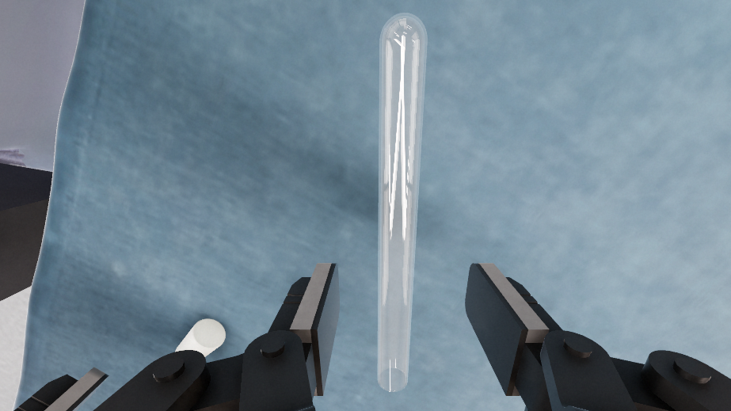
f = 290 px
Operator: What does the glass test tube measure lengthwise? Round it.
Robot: 19 centimeters
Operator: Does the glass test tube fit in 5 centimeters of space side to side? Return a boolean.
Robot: true
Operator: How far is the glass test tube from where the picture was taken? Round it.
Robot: 15 centimeters
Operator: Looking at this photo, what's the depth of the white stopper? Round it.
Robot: 18 centimeters
